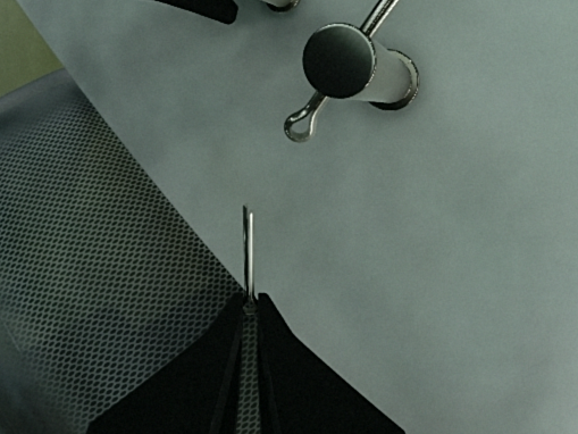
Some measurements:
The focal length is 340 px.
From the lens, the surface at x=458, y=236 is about 13 cm away.
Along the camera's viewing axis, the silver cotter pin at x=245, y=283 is 11 cm out.
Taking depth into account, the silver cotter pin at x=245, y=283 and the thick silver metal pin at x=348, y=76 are 7 cm apart.
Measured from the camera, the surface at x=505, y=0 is 10 cm away.
